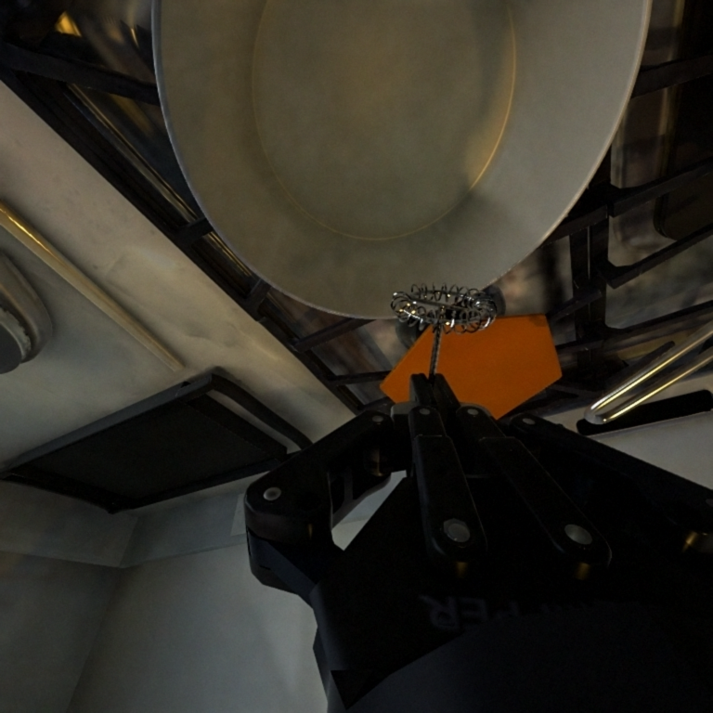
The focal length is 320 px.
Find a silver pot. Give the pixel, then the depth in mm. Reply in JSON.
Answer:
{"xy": [638, 398], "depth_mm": 190}

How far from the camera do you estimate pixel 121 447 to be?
19.59 inches

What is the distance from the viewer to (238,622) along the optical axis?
535 millimetres

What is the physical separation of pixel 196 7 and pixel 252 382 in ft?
1.146

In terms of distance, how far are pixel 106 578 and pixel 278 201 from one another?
94.0cm

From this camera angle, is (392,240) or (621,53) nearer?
(621,53)

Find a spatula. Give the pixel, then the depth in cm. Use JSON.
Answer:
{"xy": [80, 280], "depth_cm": 28.7}

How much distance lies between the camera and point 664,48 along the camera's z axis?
0.207 metres

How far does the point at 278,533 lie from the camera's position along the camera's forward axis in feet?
0.252

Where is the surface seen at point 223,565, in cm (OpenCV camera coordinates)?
(-25.7, 40.4, 61.5)

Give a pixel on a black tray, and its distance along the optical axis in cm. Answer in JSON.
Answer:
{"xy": [136, 467], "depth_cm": 55.0}

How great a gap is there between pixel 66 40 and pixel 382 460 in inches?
11.50

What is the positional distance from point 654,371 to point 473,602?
183mm

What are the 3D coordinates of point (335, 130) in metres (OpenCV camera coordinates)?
(-0.011, -0.124, 0.174)

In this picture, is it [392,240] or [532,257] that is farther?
[532,257]

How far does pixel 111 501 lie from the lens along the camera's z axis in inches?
24.76

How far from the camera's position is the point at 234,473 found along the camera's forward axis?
57.0 cm

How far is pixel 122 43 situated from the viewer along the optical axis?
20.1 cm

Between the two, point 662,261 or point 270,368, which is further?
point 270,368

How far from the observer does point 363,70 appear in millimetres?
157

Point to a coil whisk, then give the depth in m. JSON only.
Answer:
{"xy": [438, 322], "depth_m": 0.115}
